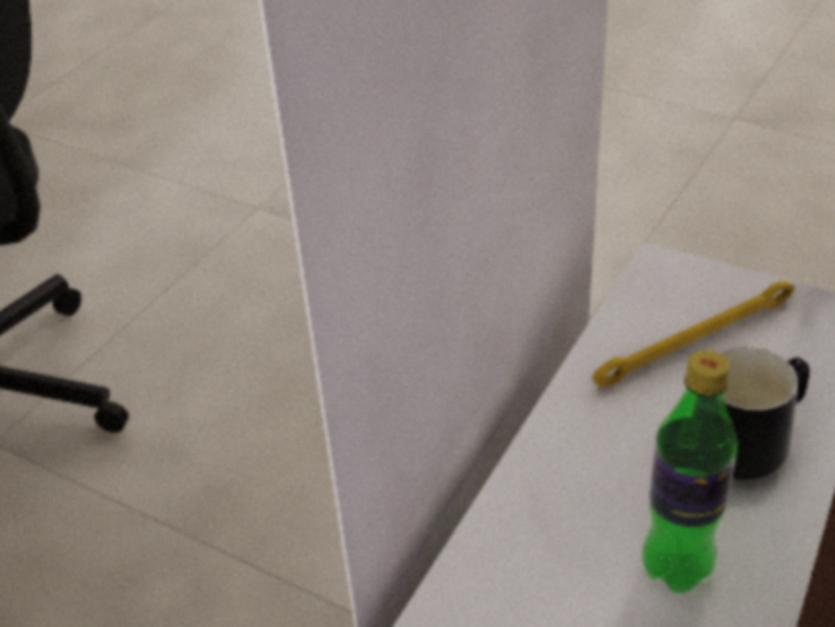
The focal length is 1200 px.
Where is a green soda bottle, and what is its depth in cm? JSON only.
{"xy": [681, 518], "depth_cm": 93.7}
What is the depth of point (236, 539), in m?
1.974
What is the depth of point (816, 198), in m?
2.585
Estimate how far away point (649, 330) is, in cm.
125.7
